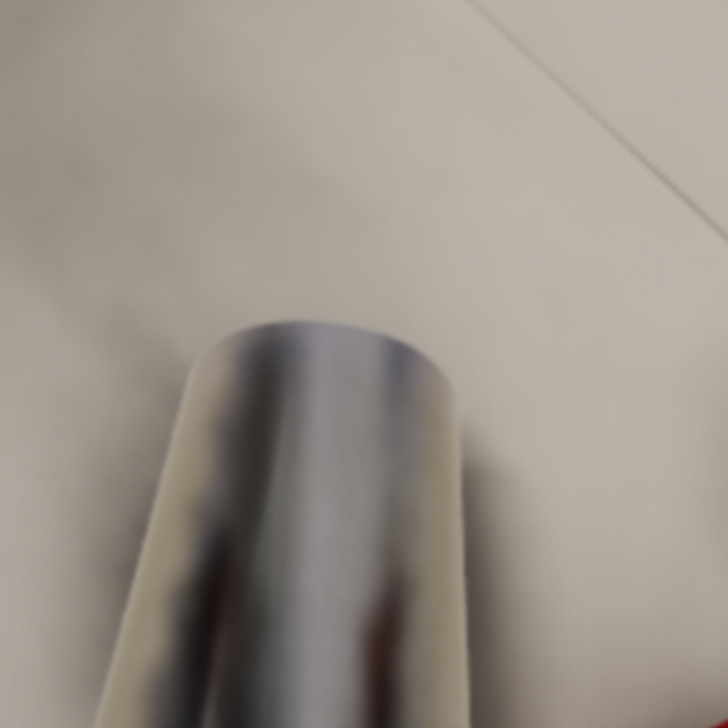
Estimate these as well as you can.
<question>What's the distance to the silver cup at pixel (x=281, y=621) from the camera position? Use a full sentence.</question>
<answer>From the viewpoint of this photo, the silver cup at pixel (x=281, y=621) is 15cm away.</answer>
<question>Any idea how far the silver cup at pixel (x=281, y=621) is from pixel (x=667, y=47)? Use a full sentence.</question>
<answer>A straight line from the silver cup at pixel (x=281, y=621) to pixel (x=667, y=47) would be 18cm long.</answer>
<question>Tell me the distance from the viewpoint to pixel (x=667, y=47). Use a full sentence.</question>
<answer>From the lens, pixel (x=667, y=47) is about 26cm away.</answer>
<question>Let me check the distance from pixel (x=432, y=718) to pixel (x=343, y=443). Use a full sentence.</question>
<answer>The segment joining pixel (x=432, y=718) and pixel (x=343, y=443) has a length of 4cm.</answer>
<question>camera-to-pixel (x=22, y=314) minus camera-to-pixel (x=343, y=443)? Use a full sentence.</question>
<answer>The depth offset of pixel (x=22, y=314) relative to pixel (x=343, y=443) is 7cm.</answer>
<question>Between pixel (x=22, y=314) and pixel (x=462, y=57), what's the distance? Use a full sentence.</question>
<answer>Pixel (x=22, y=314) and pixel (x=462, y=57) sit about 11cm from each other.</answer>
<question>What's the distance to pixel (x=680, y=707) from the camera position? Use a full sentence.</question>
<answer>Relative to the camera, pixel (x=680, y=707) sits at a depth of 19cm.</answer>
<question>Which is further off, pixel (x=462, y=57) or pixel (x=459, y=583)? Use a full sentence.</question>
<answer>In this photo, of pixel (x=462, y=57) and pixel (x=459, y=583), the more distant one is pixel (x=462, y=57).</answer>
